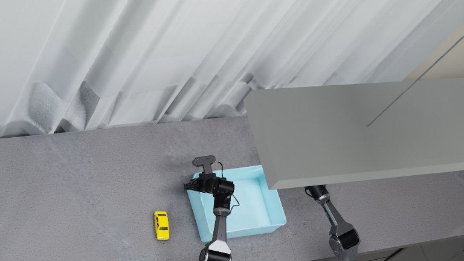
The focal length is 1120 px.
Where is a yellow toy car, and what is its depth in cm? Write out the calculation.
Pixel: (160, 227)
Opposite edges: (159, 211), (163, 240)
Size in pixels = √((163 − 159)² + (240 − 211)²) = 29 px
Actual size ≈ 10.6 cm
Distance = focal length × actual size ÷ size in pixels = 1120 × 10.6 ÷ 29 = 409.4 cm
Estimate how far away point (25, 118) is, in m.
4.036
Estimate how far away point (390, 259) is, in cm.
479.3
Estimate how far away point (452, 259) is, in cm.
522.9
